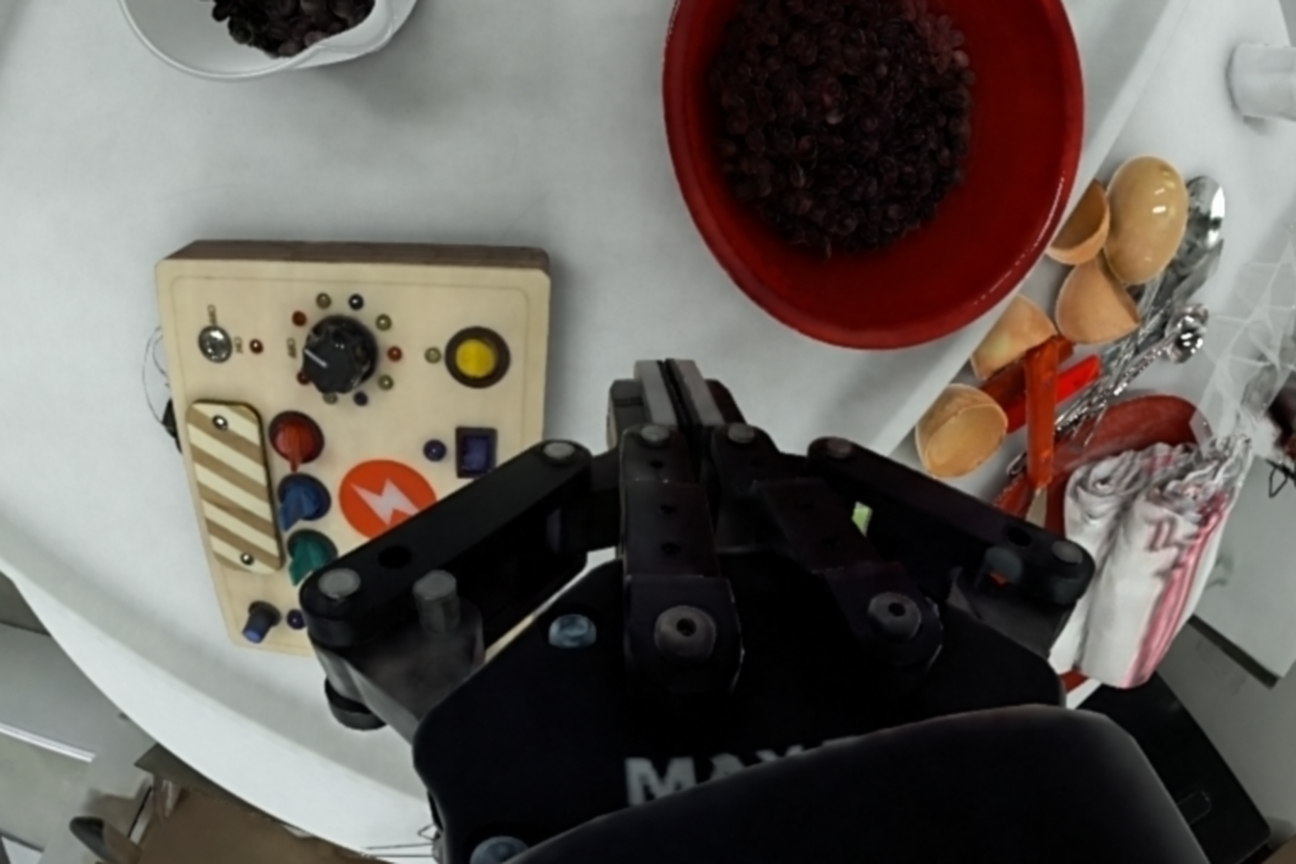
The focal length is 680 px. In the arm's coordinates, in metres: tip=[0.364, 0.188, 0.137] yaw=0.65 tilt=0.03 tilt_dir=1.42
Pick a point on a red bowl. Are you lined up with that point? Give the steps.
Red bowl: pixel (1008, 240)
Going straight down, the gripper lands at: (618, 287)
Offset right in the picture ≈ 0.144 m
Offset up in the picture ≈ 0.035 m
Picture right, in the arm's axes = (cos(yaw), sin(yaw)) = (cos(0.65), sin(0.65)) = (0.796, 0.605)
Picture up, in the arm's axes = (-sin(yaw), cos(yaw)) = (-0.605, 0.796)
Move = offset right × picture right + offset up × picture up = 0.144 × (0.796, 0.605) + 0.035 × (-0.605, 0.796) = (0.093, 0.115) m
New position = tip + move = (0.364, 0.188) + (0.093, 0.115) = (0.457, 0.303) m
Length of the move = √(0.093² + 0.115²) = 0.148 m
Lined up (within 0.02 m)? 0.148 ≥ 0.02, so no
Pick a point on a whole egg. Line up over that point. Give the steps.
Whole egg: pixel (1150, 187)
Going straight down, the gripper lands at: (618, 287)
Offset right in the picture ≈ 0.242 m
Offset up in the picture ≈ 0.064 m
Picture right, in the arm's axes = (cos(yaw), sin(yaw)) = (cos(0.65), sin(0.65)) = (0.796, 0.605)
Picture up, in the arm's axes = (-sin(yaw), cos(yaw)) = (-0.605, 0.796)
Move = offset right × picture right + offset up × picture up = 0.242 × (0.796, 0.605) + 0.064 × (-0.605, 0.796) = (0.154, 0.197) m
New position = tip + move = (0.364, 0.188) + (0.154, 0.197) = (0.518, 0.385) m
Length of the move = √(0.154² + 0.197²) = 0.250 m
Already lined up (within 0.02 m)? 0.250 ≥ 0.02, so no
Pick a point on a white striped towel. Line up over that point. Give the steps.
White striped towel: pixel (1160, 545)
Going straight down, the gripper lands at: (618, 287)
Offset right in the picture ≈ 0.286 m
Offset up in the picture ≈ -0.104 m
Picture right, in the arm's axes = (cos(yaw), sin(yaw)) = (cos(0.65), sin(0.65)) = (0.796, 0.605)
Picture up, in the arm's axes = (-sin(yaw), cos(yaw)) = (-0.605, 0.796)
Move = offset right × picture right + offset up × picture up = 0.286 × (0.796, 0.605) + (-0.104) × (-0.605, 0.796) = (0.291, 0.090) m
New position = tip + move = (0.364, 0.188) + (0.291, 0.090) = (0.655, 0.278) m
Length of the move = √(0.291² + 0.090²) = 0.305 m
Already lined up (within 0.02 m)? 0.305 ≥ 0.02, so no
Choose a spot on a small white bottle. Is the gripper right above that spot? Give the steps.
Small white bottle: pixel (1264, 73)
Going straight down, the gripper lands at: (618, 287)
Offset right in the picture ≈ 0.353 m
Offset up in the picture ≈ 0.142 m
Picture right, in the arm's axes = (cos(yaw), sin(yaw)) = (cos(0.65), sin(0.65)) = (0.796, 0.605)
Picture up, in the arm's axes = (-sin(yaw), cos(yaw)) = (-0.605, 0.796)
Move = offset right × picture right + offset up × picture up = 0.353 × (0.796, 0.605) + 0.142 × (-0.605, 0.796) = (0.195, 0.327) m
New position = tip + move = (0.364, 0.188) + (0.195, 0.327) = (0.559, 0.515) m
Length of the move = √(0.195² + 0.327²) = 0.381 m
Lined up (within 0.02 m)? 0.381 ≥ 0.02, so no
